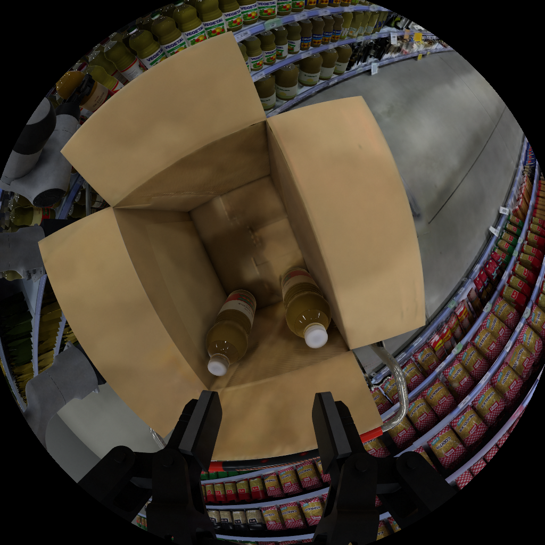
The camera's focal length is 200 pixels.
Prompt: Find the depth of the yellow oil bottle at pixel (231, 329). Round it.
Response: 32 centimeters

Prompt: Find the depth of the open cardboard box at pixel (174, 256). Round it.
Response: 34 centimeters

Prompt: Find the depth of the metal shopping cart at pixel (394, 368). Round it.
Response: 29 centimeters

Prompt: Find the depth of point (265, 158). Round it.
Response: 32 centimeters

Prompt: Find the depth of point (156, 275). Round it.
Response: 27 centimeters

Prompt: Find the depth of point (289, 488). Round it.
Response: 86 centimeters

